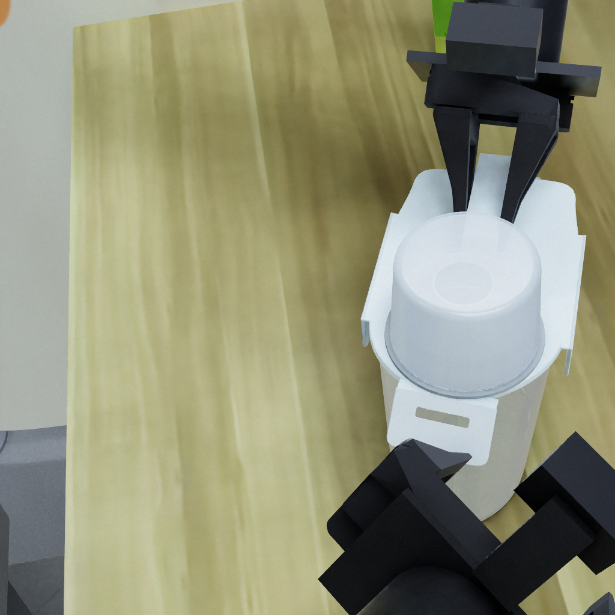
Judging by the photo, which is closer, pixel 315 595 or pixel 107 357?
pixel 315 595

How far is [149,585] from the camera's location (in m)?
0.66

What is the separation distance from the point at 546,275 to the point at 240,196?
13.95 inches

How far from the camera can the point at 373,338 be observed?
570mm

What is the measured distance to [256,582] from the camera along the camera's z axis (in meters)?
0.66

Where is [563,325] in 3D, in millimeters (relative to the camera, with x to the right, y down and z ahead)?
(137, 10, 564)

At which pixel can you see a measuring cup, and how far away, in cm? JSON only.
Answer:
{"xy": [439, 298], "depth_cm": 50.7}

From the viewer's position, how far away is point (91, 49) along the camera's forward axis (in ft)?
3.37

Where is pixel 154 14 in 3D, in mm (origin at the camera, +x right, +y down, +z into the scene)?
(-153, -294, 1056)

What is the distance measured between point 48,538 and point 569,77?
1189mm

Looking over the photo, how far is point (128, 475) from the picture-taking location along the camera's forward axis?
0.71m

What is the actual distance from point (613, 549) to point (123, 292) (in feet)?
1.72

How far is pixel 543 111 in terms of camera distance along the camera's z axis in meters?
0.55

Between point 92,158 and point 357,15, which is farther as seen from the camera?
point 357,15

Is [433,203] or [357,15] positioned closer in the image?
[433,203]

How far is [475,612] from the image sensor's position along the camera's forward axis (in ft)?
1.33

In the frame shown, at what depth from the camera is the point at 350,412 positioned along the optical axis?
73.1cm

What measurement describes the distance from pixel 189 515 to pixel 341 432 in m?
0.12
